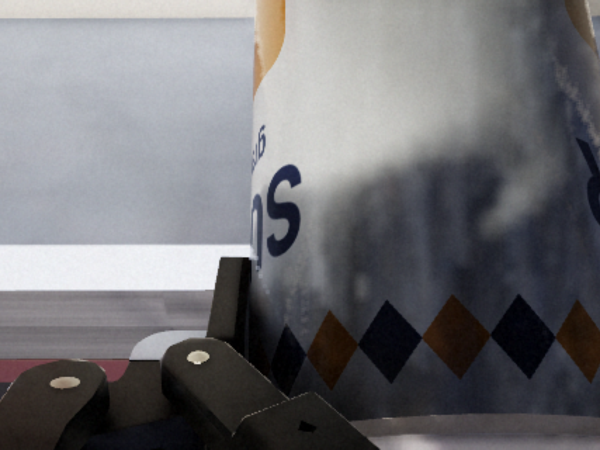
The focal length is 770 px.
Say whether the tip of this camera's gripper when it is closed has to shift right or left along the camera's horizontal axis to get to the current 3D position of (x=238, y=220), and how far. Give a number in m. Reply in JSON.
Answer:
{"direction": "left", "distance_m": 0.045}

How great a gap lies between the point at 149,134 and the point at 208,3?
0.088 m

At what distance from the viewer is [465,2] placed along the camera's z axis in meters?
0.136

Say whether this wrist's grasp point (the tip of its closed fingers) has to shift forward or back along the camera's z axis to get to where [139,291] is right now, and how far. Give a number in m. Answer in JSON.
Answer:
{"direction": "forward", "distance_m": 1.257}

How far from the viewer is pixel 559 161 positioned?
0.416ft

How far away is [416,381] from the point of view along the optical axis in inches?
4.34

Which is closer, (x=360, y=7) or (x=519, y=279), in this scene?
(x=519, y=279)

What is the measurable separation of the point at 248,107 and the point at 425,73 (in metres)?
0.152

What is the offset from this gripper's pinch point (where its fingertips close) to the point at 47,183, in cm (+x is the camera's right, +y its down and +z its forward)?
(-10.6, -2.6, 7.0)

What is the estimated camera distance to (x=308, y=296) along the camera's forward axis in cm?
12.5

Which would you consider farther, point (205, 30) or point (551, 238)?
point (205, 30)

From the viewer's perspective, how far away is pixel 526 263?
0.116 meters

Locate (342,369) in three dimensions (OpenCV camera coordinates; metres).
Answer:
(0.006, 0.022, 0.116)

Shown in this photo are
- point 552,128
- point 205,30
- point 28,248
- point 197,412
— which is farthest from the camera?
point 205,30

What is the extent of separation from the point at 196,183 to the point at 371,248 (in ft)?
0.430

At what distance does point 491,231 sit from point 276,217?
1.52 inches

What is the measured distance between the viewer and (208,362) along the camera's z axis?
0.376 feet

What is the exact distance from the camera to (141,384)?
11.9cm

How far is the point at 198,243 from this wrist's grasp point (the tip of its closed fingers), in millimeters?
75

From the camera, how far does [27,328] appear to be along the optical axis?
4.904 feet

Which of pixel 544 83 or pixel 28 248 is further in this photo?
pixel 28 248

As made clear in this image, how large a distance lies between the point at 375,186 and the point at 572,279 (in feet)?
0.108

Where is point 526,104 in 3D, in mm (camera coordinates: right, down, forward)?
(37, -20, 129)

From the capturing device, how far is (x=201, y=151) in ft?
0.840

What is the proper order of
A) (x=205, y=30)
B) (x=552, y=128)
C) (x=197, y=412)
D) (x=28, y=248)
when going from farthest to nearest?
(x=205, y=30) → (x=28, y=248) → (x=552, y=128) → (x=197, y=412)

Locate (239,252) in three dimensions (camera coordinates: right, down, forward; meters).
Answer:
(-0.018, 0.008, 0.223)
